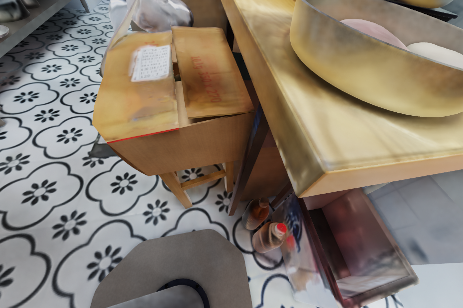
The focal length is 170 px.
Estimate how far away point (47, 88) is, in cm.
104.3
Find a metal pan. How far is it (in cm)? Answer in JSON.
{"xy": [381, 85], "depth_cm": 12.9}
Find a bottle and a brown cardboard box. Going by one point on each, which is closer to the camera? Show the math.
Bottle: at (257, 206), depth ≈ 60.7 cm
Brown cardboard box: at (165, 110), depth ≈ 31.9 cm
Depths: 31.9 < 60.7
Closer: brown cardboard box
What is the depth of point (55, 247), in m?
0.609
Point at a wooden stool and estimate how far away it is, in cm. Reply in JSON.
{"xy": [171, 180], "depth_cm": 52.8}
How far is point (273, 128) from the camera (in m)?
0.166
